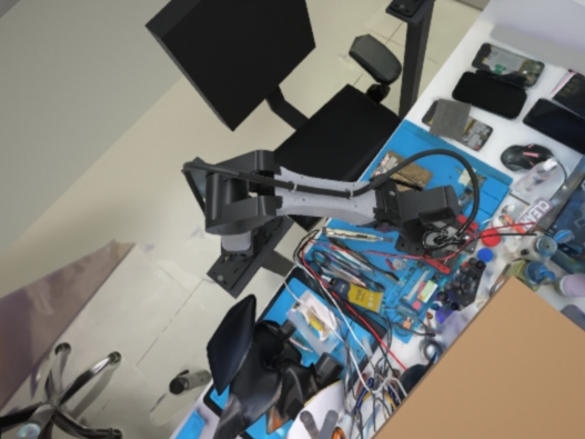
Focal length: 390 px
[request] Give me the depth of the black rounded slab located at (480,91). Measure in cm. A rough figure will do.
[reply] I'd say 92 cm.
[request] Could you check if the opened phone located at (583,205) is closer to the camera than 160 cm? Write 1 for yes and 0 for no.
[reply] 1
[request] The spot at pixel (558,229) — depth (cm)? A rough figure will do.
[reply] Approximately 80 cm.
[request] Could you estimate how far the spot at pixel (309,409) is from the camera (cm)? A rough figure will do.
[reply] That's 70 cm.
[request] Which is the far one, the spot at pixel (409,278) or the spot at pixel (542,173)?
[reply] The spot at pixel (409,278) lies farther out.
